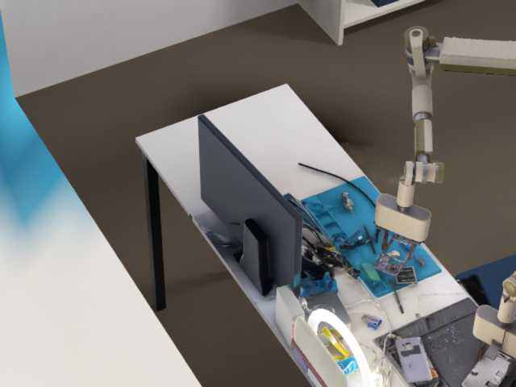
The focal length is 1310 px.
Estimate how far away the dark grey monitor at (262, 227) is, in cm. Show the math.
Real size: about 54.9 cm
Endpoints: (197, 116), (300, 291)
Size in the image = sqrt((300 - 197)^2 + (291 - 116)^2) = 203 px
Distance from the camera = focal length * real size / size in the image = 1310 * 54.9 / 203 = 354.3 cm
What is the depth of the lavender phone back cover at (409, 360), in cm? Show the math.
Real size: about 7.2 cm
Endpoints: (400, 363), (426, 356)
Size in the image = sqrt((426 - 400)^2 + (363 - 356)^2) = 27 px
Distance from the camera = focal length * real size / size in the image = 1310 * 7.2 / 27 = 349.3 cm
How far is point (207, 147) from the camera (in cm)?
356.5
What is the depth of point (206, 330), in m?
4.50
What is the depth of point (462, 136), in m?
5.21
